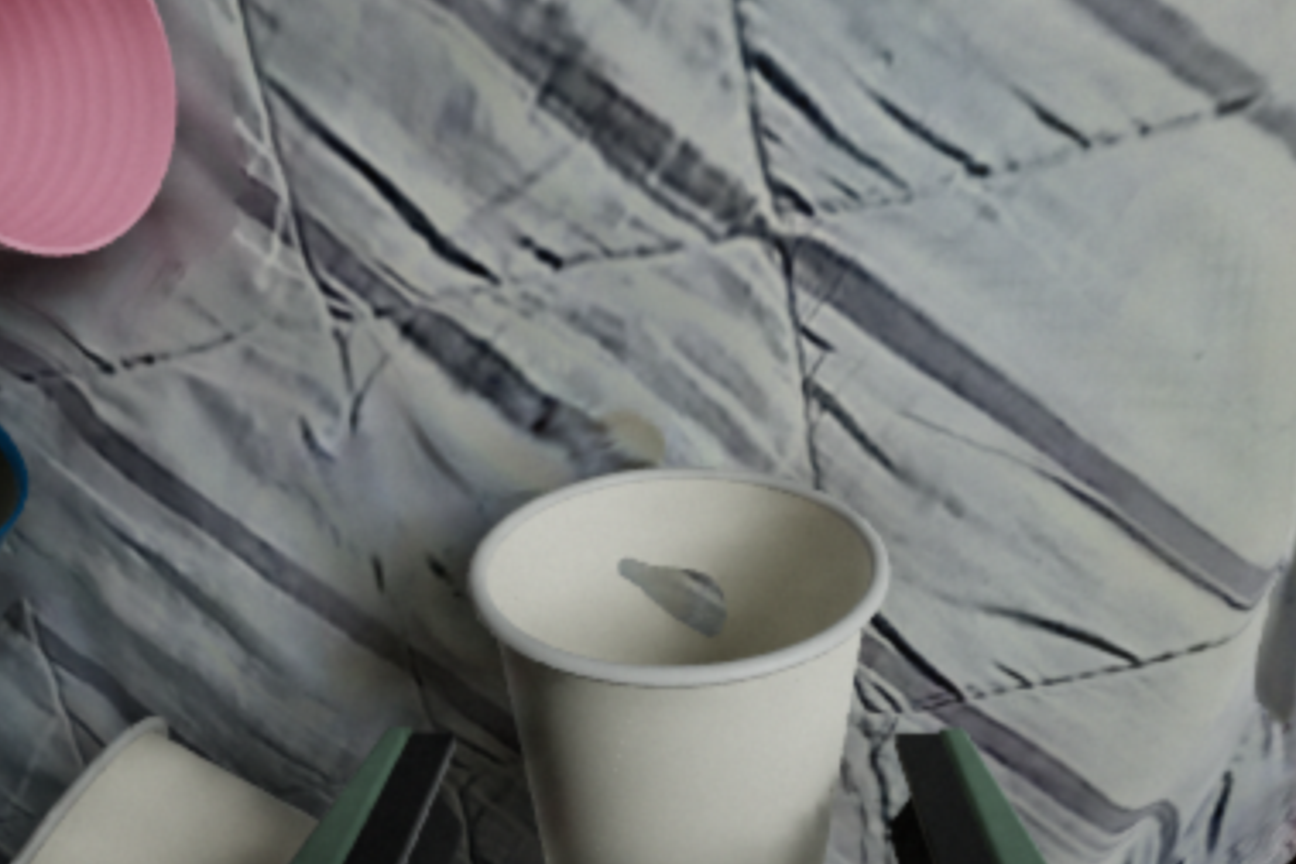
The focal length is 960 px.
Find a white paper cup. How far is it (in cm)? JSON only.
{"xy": [687, 745], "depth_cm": 14.2}
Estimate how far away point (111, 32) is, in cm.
18.9
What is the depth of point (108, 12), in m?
0.187
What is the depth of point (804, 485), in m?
0.189
